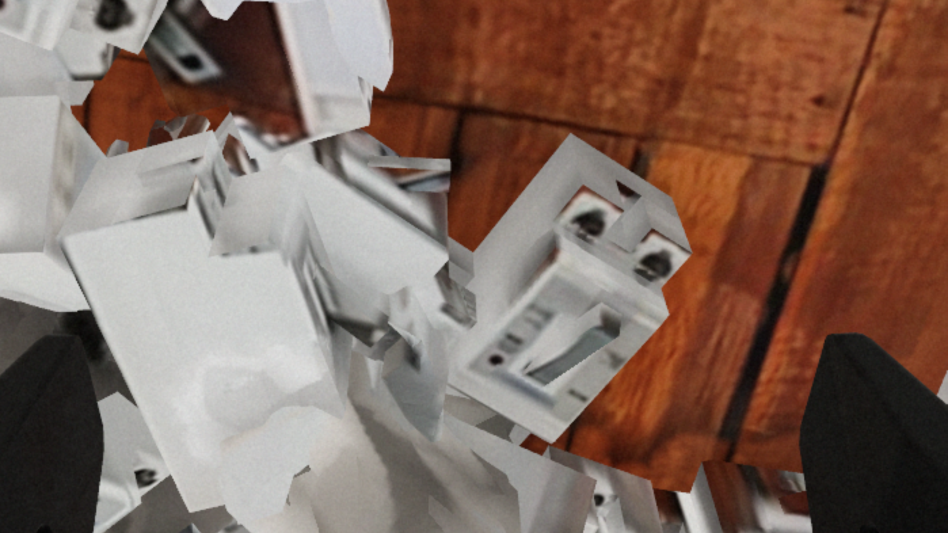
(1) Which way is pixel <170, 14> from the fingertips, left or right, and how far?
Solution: 2 inches left
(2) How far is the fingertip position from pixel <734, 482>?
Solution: approximately 10 inches
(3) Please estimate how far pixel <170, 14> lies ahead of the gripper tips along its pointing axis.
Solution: approximately 6 inches
